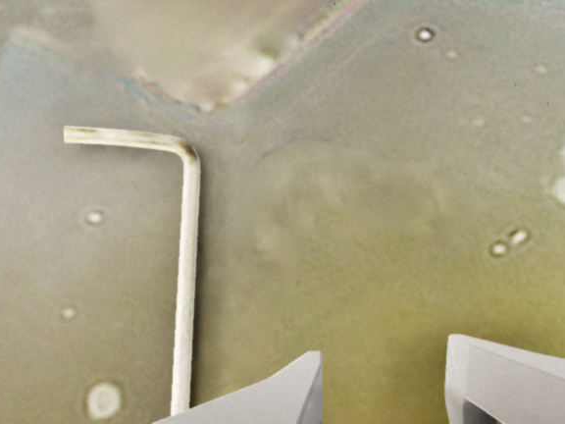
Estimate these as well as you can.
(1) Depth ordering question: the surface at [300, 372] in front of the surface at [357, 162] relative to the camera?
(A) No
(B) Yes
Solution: B
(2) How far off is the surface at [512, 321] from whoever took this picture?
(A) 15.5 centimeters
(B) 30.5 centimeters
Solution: A
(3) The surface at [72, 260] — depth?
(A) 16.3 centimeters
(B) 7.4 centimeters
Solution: A
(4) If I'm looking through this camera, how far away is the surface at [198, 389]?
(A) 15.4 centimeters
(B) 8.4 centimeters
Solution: A
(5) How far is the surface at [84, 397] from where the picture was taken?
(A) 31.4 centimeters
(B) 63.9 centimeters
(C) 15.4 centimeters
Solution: C
